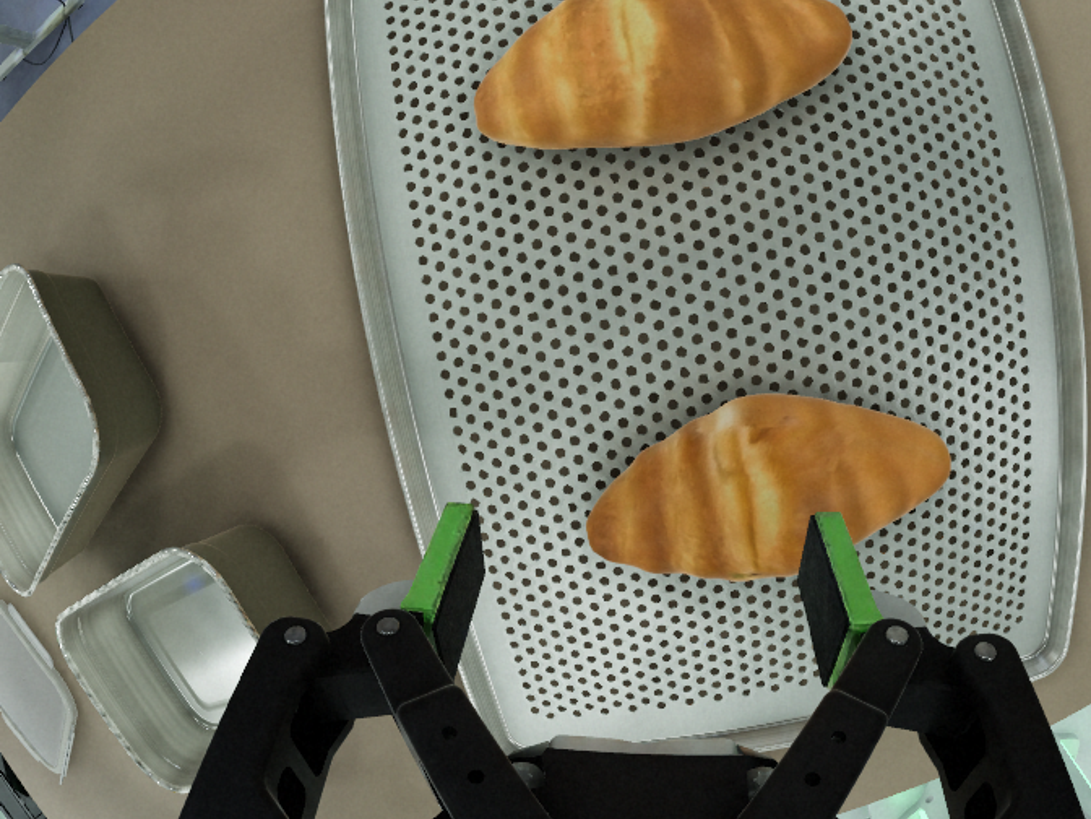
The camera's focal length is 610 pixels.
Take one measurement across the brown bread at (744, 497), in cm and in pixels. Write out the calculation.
True size ≈ 12.1 cm
Edges: (619, 563), (897, 417)
Size in the image = √((897 - 619)² + (563 - 417)²) = 314 px
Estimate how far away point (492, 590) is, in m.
0.266
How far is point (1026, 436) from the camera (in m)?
0.241
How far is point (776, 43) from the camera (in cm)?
18.7
